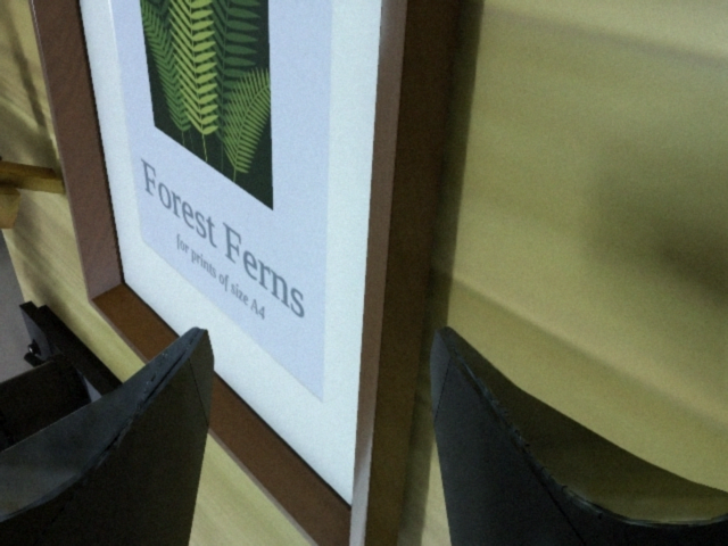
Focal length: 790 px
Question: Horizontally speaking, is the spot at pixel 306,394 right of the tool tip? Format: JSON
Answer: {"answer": false}

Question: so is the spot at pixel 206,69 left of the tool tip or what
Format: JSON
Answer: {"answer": true}

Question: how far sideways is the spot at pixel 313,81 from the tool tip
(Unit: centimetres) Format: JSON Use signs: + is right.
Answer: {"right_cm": -0.5}

